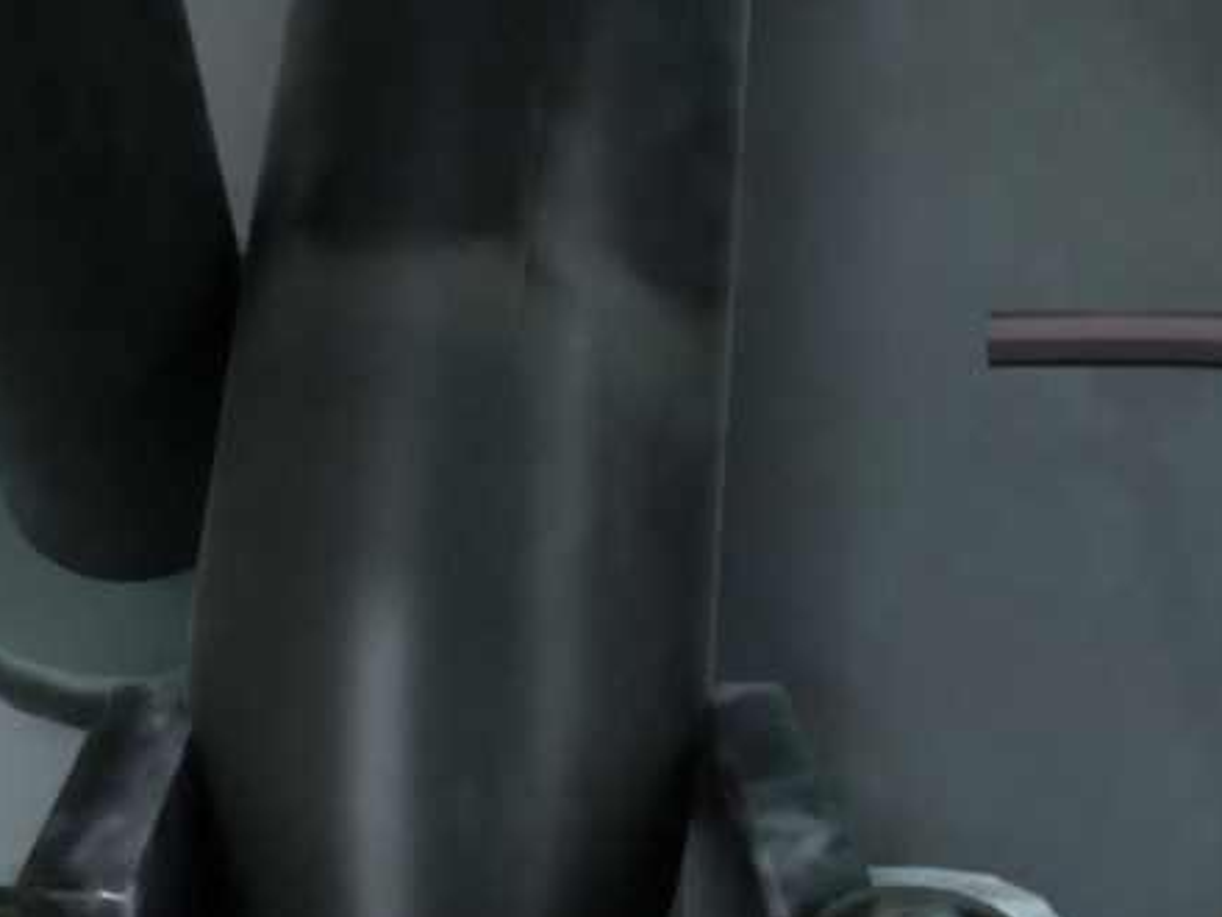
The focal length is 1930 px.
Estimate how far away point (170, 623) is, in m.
0.177
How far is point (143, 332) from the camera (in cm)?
14.3
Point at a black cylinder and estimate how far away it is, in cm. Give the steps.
Position in the image: (495, 379)
Edges: (233, 331), (730, 365)
Apparent size = √((730 − 233)² + (365 − 331)²) = 498 px
True size ≈ 3.7 cm
Distance from the camera = focal length × true size ÷ apparent size = 1930 × 3.7 ÷ 498 = 14.3 cm
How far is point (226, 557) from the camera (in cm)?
13.5
